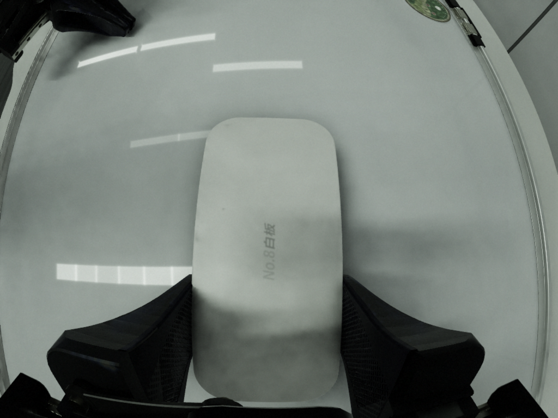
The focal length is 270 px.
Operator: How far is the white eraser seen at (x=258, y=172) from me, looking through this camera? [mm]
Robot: 113 mm
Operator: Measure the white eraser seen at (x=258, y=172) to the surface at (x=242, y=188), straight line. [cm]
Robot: 1 cm
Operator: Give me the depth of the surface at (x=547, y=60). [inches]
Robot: 6 in
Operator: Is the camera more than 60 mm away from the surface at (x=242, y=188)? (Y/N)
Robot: Y
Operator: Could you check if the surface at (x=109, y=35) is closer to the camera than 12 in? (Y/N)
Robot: Y
